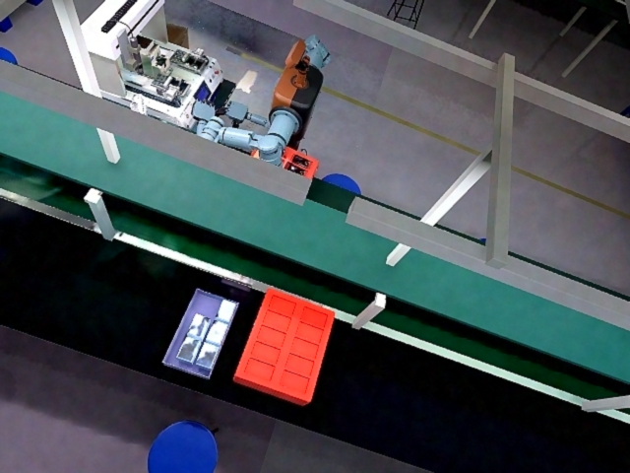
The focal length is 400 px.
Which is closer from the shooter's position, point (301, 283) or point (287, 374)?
point (287, 374)

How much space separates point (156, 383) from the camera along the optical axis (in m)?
2.318

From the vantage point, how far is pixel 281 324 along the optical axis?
169.8 centimetres

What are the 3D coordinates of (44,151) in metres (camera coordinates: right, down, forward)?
(-1.052, -0.332, 1.576)

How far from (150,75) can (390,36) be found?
1.571 metres

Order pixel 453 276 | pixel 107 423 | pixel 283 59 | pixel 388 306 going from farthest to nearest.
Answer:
1. pixel 283 59
2. pixel 107 423
3. pixel 388 306
4. pixel 453 276

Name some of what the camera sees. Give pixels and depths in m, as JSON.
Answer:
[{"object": "red tray", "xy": [287, 159], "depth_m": 2.096}, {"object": "small white block", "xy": [225, 317], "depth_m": 1.726}]

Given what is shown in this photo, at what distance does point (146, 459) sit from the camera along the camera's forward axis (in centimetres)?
214.2

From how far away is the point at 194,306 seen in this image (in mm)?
1773

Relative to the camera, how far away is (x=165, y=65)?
2.247m

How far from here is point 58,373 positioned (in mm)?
2233

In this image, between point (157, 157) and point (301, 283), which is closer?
point (157, 157)

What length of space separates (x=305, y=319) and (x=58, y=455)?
1519 millimetres

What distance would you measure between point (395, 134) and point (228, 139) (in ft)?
7.455

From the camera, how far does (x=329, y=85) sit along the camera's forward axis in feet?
12.451

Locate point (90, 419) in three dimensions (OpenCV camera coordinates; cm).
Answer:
(-120.6, 97.9, 216.9)

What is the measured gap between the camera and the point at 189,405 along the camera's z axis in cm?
230.5

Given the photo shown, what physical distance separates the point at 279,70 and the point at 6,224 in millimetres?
2665
